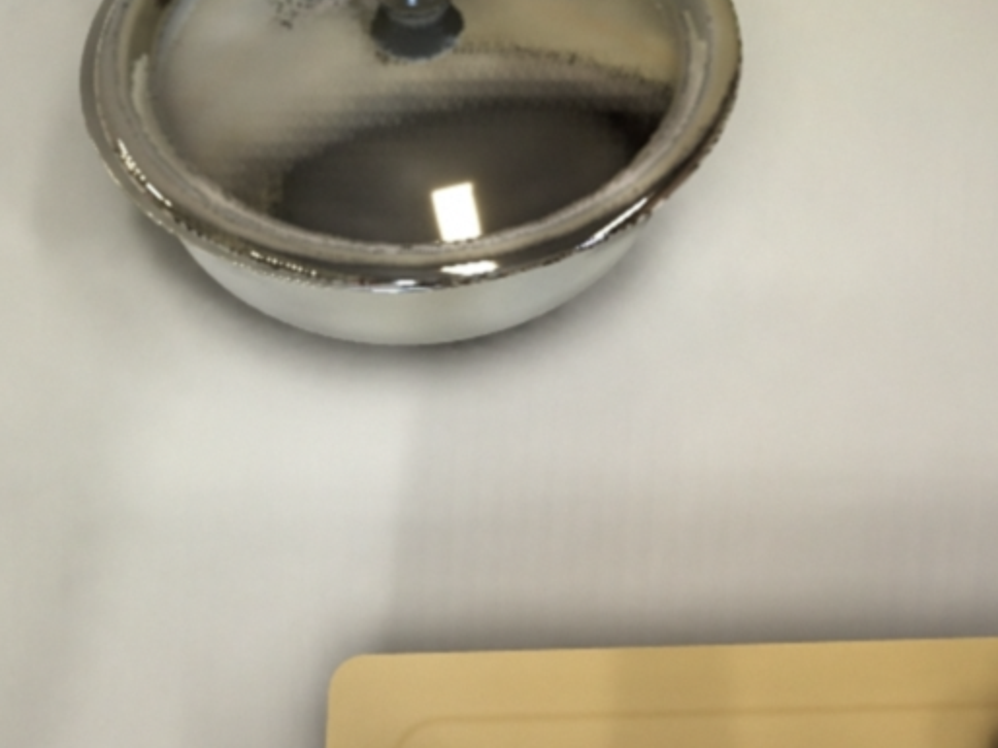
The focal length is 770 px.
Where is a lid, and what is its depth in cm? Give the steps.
Position in the image: (468, 113)
Opposite edges: (95, 76), (741, 76)
Size in the image = 741 - 95 = 646 px
Physical size ~ 9.3 cm
Distance from the camera = focal length * physical size / size in the image = 770 * 9.3 / 646 = 11.1 cm
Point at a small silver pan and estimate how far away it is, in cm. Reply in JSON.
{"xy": [449, 311], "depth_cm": 10.8}
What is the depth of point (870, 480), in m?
0.108
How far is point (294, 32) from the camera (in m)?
0.112
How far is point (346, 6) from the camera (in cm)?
11.3
